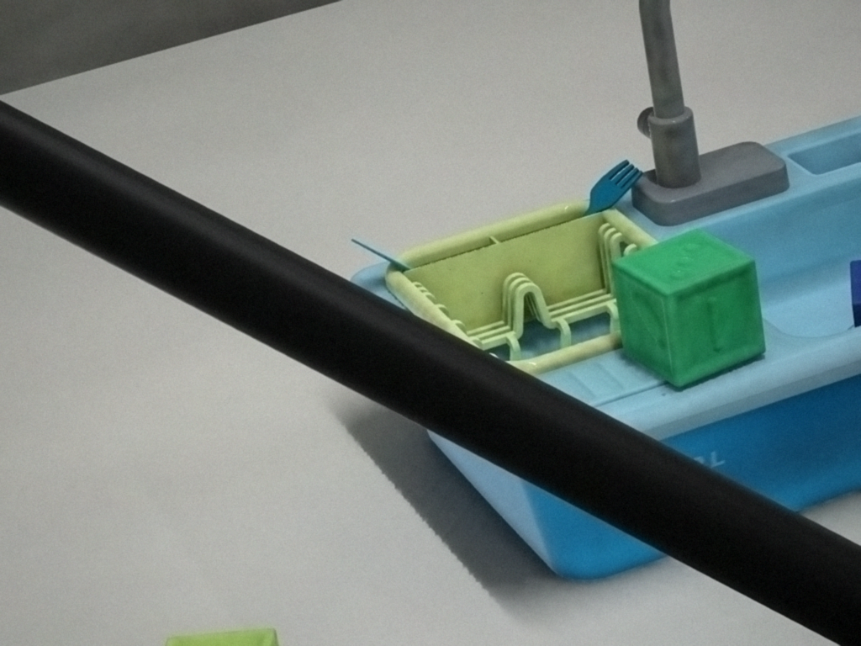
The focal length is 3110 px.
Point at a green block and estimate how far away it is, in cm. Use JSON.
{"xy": [665, 296], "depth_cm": 154.7}
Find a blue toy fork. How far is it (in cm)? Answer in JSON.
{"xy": [607, 189], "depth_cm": 177.1}
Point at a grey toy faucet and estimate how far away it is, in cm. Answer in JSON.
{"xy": [708, 176], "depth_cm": 176.9}
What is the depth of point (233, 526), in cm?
172.1
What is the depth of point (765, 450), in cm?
160.5
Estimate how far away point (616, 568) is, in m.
1.608
